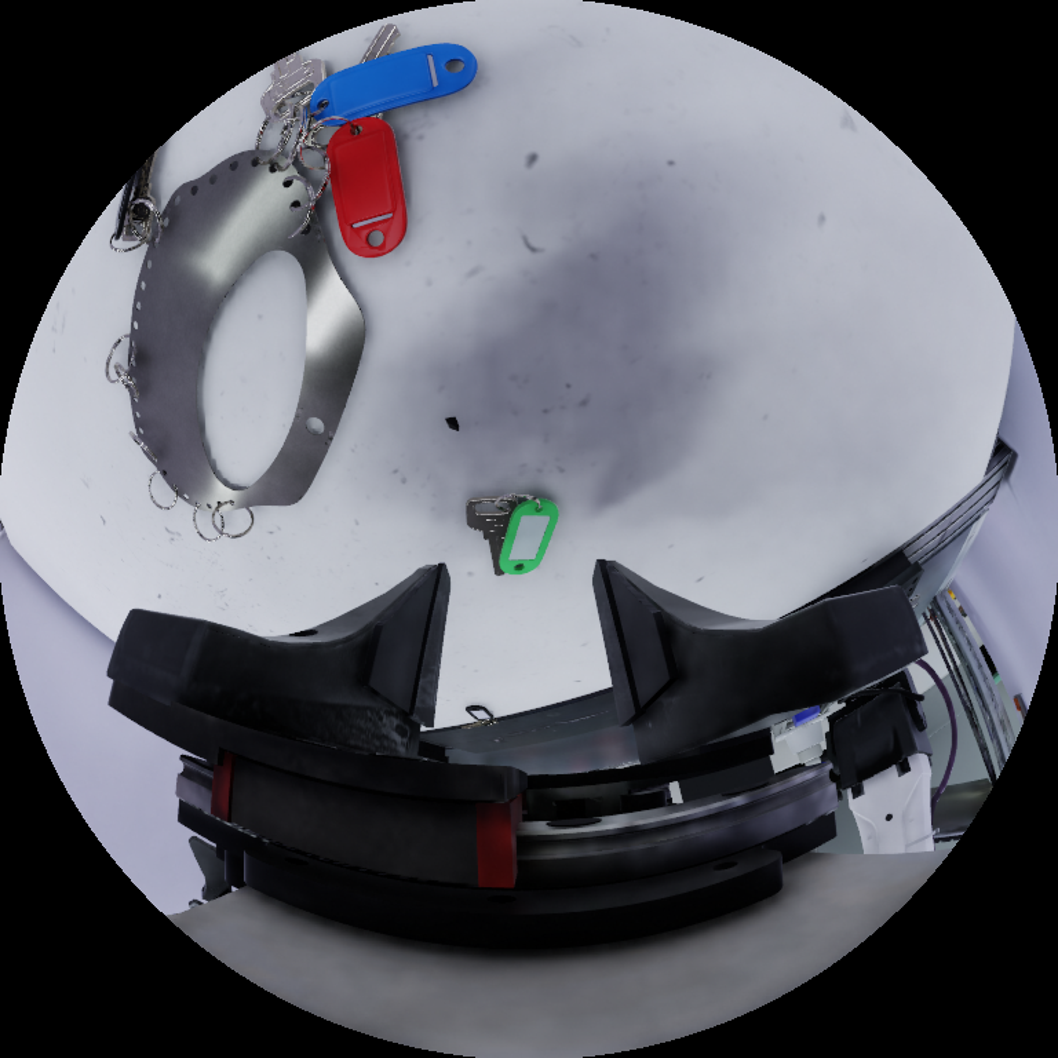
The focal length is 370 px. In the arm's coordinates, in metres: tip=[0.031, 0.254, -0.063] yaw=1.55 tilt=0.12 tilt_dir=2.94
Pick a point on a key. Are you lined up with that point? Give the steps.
Key: pixel (514, 544)
Where the gripper would land: (517, 521)
Offset right in the picture ≈ -0.002 m
Offset up in the picture ≈ -0.015 m
Picture right, in the arm's axes = (cos(yaw), sin(yaw)) = (cos(1.55), sin(1.55)) = (0.021, 1.000)
Picture up, in the arm's axes = (-sin(yaw), cos(yaw)) = (-1.000, 0.021)
Move = offset right × picture right + offset up × picture up = -0.002 × (0.021, 1.000) + (-0.015) × (-1.000, 0.021) = (0.015, -0.002) m
New position = tip + move = (0.031, 0.254) + (0.015, -0.002) = (0.046, 0.252) m
Distance to move = √(0.015² + (-0.002)²) = 0.015 m
Lined up (within 0.02 m)? 0.015 < 0.02, so yes
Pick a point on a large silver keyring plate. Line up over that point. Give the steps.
Large silver keyring plate: pixel (267, 225)
Where the gripper would land: (517, 521)
Offset right in the picture ≈ -0.075 m
Offset up in the picture ≈ 0.131 m
Picture right, in the arm's axes = (cos(yaw), sin(yaw)) = (cos(1.55), sin(1.55)) = (0.021, 1.000)
Picture up, in the arm's axes = (-sin(yaw), cos(yaw)) = (-1.000, 0.021)
Move = offset right × picture right + offset up × picture up = -0.075 × (0.021, 1.000) + 0.131 × (-1.000, 0.021) = (-0.133, -0.072) m
New position = tip + move = (0.031, 0.254) + (-0.133, -0.072) = (-0.102, 0.182) m
Distance to move = √((-0.133)² + (-0.072)²) = 0.151 m
Already lined up (within 0.02 m)? 0.151 ≥ 0.02, so no
